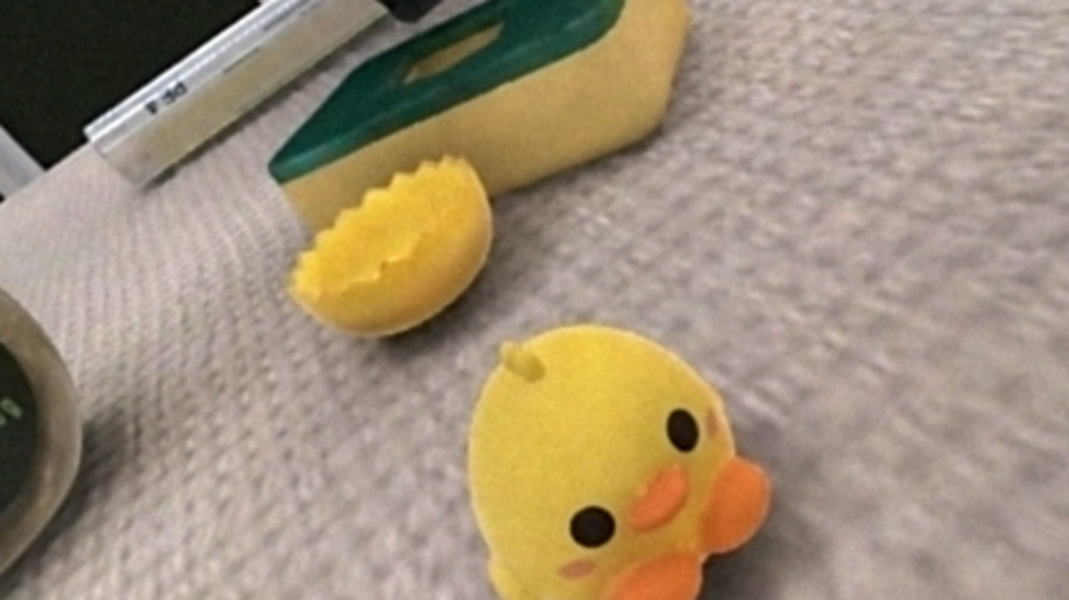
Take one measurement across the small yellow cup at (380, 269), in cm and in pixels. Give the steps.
Real span: about 4.4 cm
Opposite edges: (319, 319), (482, 186)
Apparent span = sqrt((482 - 319)^2 + (319 - 186)^2) = 210 px
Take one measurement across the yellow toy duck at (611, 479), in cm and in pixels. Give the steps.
Real span: about 3.5 cm
Opposite edges: (469, 455), (768, 507)
Apparent span = sqrt((768 - 469)^2 + (507 - 455)^2) = 303 px
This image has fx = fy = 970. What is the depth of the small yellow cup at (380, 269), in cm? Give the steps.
Depth = focal length * real span / apparent span = 970 * 4.4 / 210 = 20.3 cm
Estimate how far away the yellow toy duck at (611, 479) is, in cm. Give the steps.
Depth = focal length * real span / apparent span = 970 * 3.5 / 303 = 11.2 cm
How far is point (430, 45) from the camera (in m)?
0.277
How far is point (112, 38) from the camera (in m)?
1.392
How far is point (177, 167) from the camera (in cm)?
51.1
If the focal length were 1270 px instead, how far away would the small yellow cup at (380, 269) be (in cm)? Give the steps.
Depth = focal length * real span / apparent span = 1270 * 4.4 / 210 = 26.6 cm
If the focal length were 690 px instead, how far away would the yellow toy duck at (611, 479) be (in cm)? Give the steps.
Depth = focal length * real span / apparent span = 690 * 3.5 / 303 = 8.0 cm
